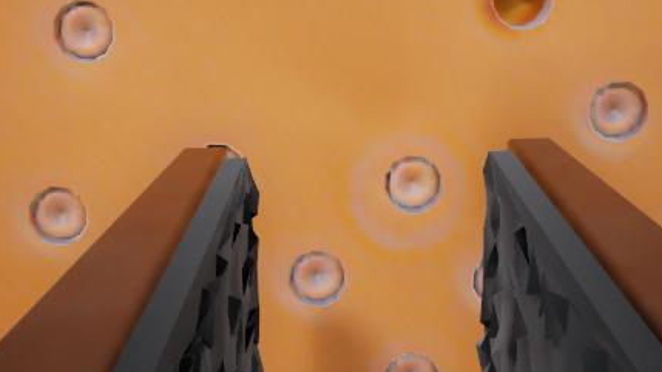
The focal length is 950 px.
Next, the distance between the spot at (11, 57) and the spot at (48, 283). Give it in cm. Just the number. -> 2.9
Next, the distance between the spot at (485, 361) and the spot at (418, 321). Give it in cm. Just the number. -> 3.7
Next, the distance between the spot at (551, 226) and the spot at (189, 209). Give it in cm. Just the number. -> 2.5
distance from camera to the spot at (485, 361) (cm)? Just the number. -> 8.7
